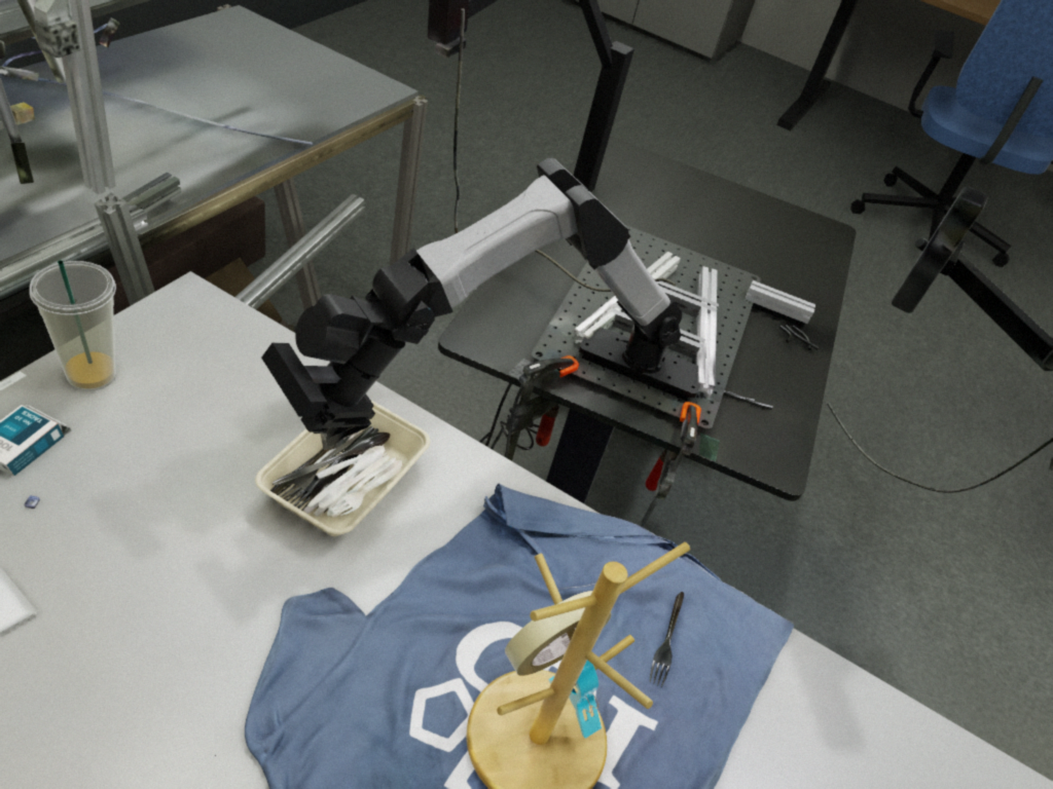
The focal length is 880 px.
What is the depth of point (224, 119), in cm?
185.7
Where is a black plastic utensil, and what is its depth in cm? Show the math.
Position in the image: (358, 448)
Edges: (272, 483), (389, 433)
Size in the image = √((389 − 272)² + (483 − 433)²) = 127 px
Physical size ≈ 18.6 cm
Depth = focal length × physical size / size in the image = 880 × 18.6 / 127 = 128.9 cm
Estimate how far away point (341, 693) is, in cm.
101.7
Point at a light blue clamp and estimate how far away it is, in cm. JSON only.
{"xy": [587, 684], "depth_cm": 93.5}
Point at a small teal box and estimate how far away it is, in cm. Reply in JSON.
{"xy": [40, 436], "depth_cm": 116.4}
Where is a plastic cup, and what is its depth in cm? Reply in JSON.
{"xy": [80, 354], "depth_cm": 120.5}
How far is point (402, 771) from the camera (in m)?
0.964
